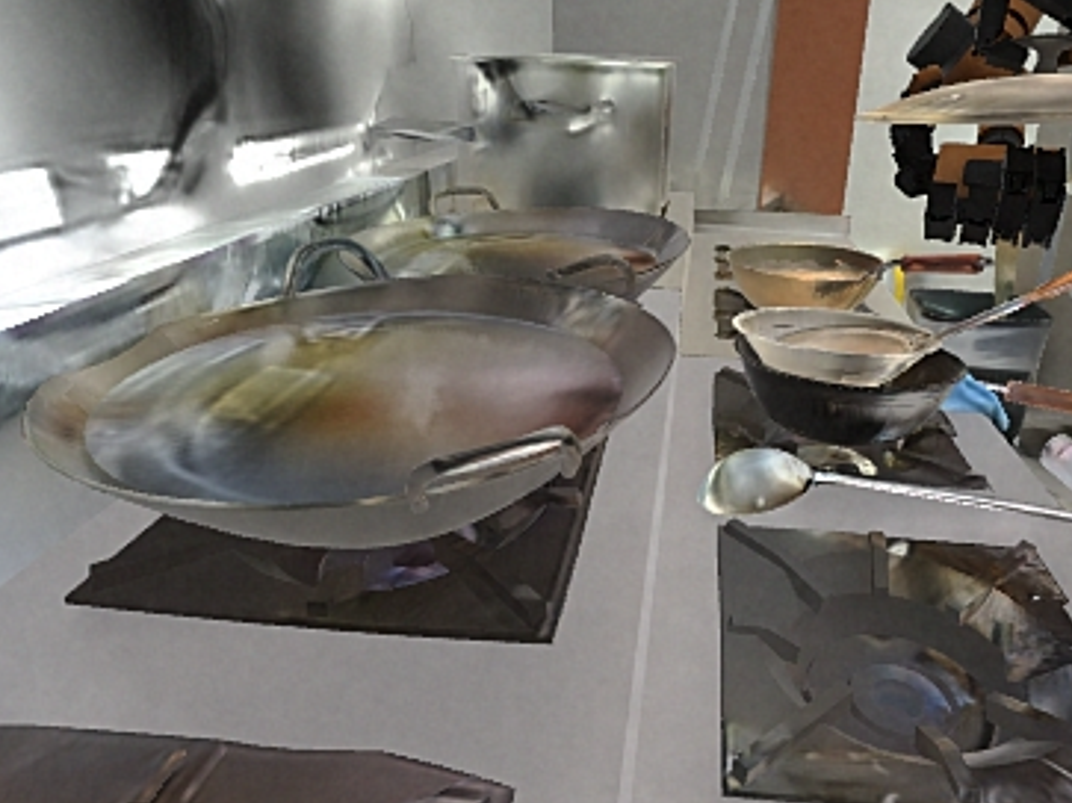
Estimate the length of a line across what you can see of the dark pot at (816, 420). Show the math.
Real size ≈ 21.5 cm
Edges: (750, 387), (944, 401)
Apparent size = √((944 − 750)² + (401 − 387)²) = 195 px
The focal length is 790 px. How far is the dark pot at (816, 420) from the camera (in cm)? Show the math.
Distance from the camera = focal length × real size / apparent size = 790 × 21.5 / 195 = 87.1 cm
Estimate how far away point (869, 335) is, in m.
1.046
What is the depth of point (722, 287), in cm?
156.9
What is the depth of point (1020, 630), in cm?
66.0
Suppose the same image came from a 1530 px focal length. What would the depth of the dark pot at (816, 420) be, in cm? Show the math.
Distance from the camera = focal length × real size / apparent size = 1530 × 21.5 / 195 = 168.7 cm
